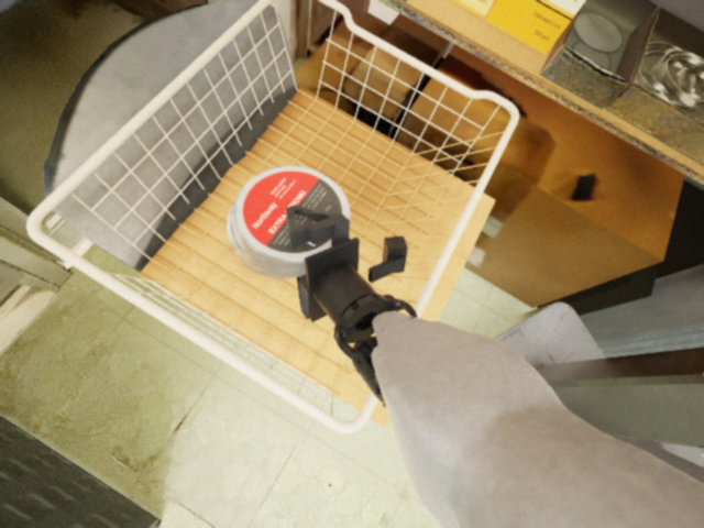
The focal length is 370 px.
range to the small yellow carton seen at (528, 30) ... 82.3cm
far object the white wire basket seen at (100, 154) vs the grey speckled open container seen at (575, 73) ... the grey speckled open container
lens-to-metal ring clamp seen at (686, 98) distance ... 80.1cm
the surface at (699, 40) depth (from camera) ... 86.5cm
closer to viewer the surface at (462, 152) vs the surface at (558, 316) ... the surface at (462, 152)
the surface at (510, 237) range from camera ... 110.1cm
